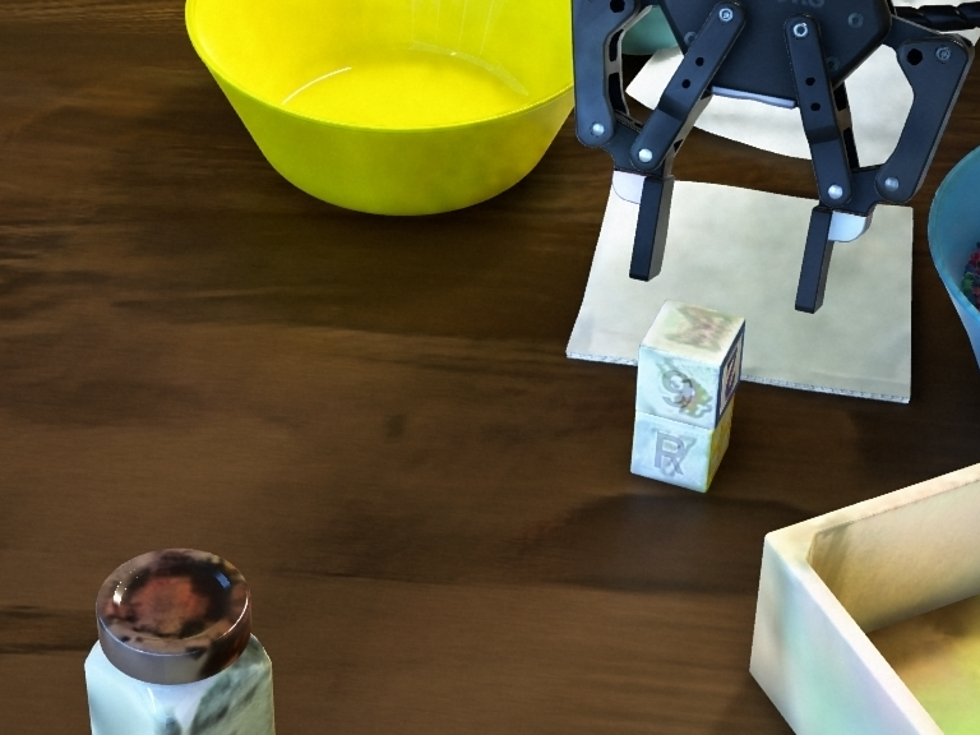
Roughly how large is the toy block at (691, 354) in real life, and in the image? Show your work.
Actual size ≈ 4.1 cm
Edge pixels: (675, 420), (703, 307)
Size in the image = √((703 - 675)² + (420 - 307)²) = 116 px
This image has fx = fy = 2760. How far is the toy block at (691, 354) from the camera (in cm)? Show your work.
Distance = focal length · actual size / size in the image = 2760 · 4.1 / 116 = 97.6 cm
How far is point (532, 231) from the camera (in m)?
1.11
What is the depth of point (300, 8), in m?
1.18
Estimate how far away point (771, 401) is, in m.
1.03
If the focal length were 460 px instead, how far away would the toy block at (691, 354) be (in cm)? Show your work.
Distance = focal length · actual size / size in the image = 460 · 4.1 / 116 = 16.3 cm
